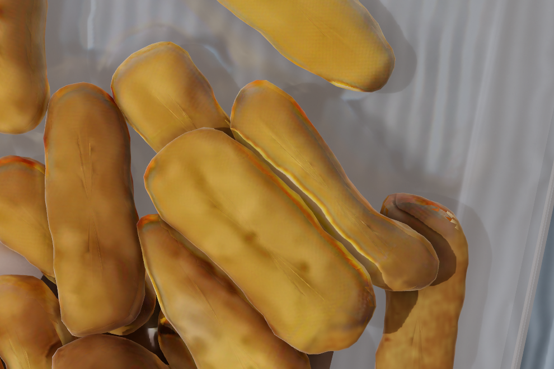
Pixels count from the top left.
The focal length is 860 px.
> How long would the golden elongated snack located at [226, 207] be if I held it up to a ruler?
The actual length of the golden elongated snack located at [226, 207] is close to 12.0 centimeters.
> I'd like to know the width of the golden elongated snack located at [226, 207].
Width-wise, the golden elongated snack located at [226, 207] comes in at 4.7 centimeters.
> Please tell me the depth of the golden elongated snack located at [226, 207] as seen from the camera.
The golden elongated snack located at [226, 207] lies at roughly 37.3 centimeters from the camera.
